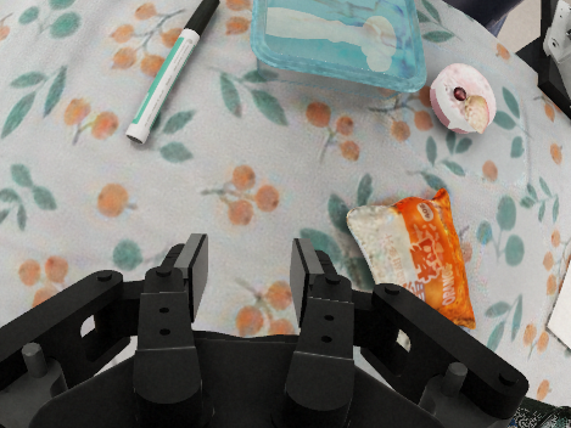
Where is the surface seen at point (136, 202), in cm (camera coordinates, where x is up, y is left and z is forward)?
(0.9, 10.9, 25.8)

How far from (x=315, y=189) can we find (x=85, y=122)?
19.0cm

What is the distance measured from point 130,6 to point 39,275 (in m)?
0.243

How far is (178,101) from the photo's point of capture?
10.76 inches

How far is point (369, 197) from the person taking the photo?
0.296 metres

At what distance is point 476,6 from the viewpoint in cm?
48.6

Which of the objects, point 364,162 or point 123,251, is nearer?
point 123,251

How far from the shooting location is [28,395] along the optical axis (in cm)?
6.0

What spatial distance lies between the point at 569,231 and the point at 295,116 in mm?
346

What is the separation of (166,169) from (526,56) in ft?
1.702

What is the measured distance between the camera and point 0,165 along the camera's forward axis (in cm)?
23.6

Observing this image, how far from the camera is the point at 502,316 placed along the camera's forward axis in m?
0.313

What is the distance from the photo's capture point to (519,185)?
13.21 inches

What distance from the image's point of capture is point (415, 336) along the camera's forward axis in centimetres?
9.2

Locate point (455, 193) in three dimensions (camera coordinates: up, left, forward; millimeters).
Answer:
(19, -156, 315)

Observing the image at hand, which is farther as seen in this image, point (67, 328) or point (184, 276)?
point (184, 276)

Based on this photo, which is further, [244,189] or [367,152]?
[367,152]

